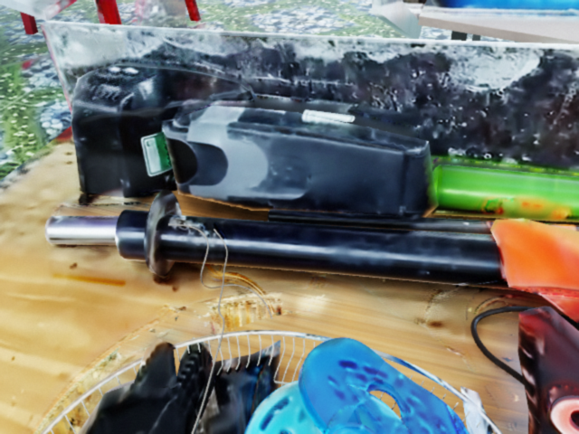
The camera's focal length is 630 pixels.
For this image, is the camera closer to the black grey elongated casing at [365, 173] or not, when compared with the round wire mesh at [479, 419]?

No.

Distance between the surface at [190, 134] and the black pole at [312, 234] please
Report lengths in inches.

7.3

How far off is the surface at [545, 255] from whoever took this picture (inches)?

22.5

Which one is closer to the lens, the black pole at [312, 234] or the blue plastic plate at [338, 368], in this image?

blue plastic plate

